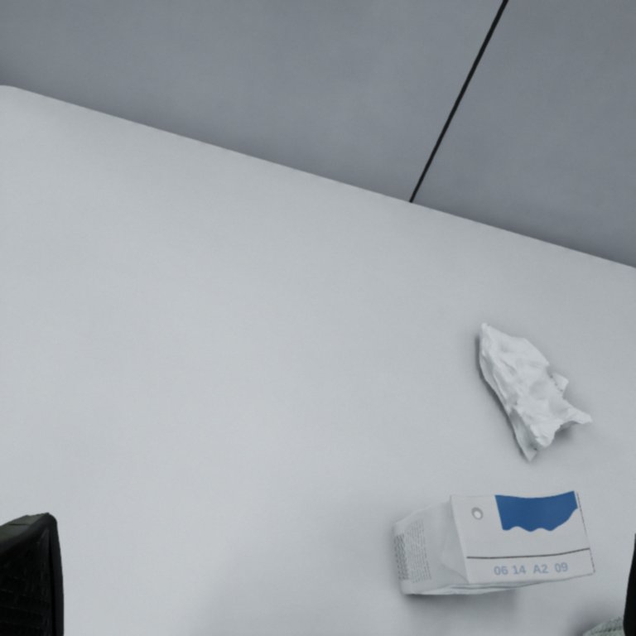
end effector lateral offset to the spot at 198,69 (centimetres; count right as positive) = -9.4
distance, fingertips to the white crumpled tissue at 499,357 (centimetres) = 32.0
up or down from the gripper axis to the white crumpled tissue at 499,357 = down
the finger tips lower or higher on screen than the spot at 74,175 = lower
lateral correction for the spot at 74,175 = left
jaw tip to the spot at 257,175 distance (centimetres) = 41.3
